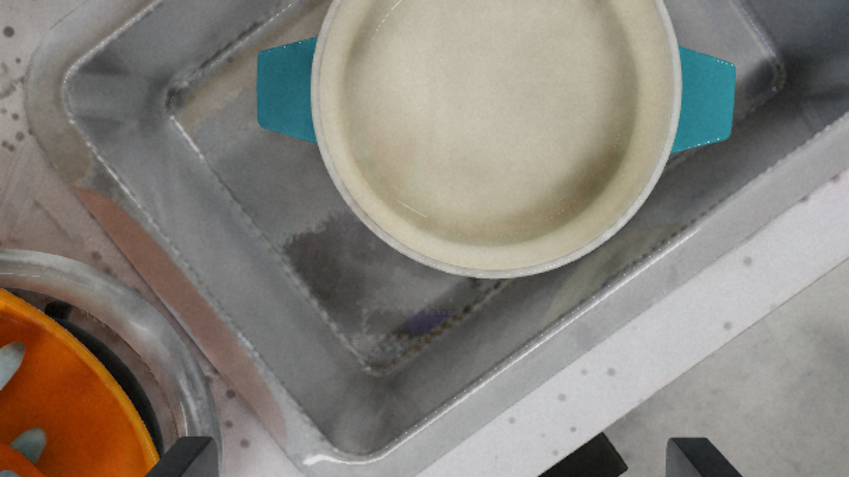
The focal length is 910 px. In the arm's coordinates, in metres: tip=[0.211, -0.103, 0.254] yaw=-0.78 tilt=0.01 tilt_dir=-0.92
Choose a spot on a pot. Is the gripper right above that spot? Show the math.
Pot: pixel (540, 114)
Where the gripper would land: (438, 305)
Gap right in the image ≈ 0.040 m
Gap up in the image ≈ 0.078 m
Image right, in the arm's axes = (cos(yaw), sin(yaw)) = (cos(-0.78), sin(-0.78)) = (0.711, -0.703)
Image up, in the arm's axes = (-sin(yaw), cos(yaw)) = (0.703, 0.711)
Move = gap right × image right + gap up × image up = 0.040 × (0.711, -0.703) + 0.078 × (0.703, 0.711) = (0.083, 0.027) m
New position = tip + move = (0.211, -0.103) + (0.083, 0.027) = (0.294, -0.076) m
Distance to move = √(0.083² + 0.027²) = 0.087 m
Lined up (within 0.02 m)? 0.087 ≥ 0.02, so no
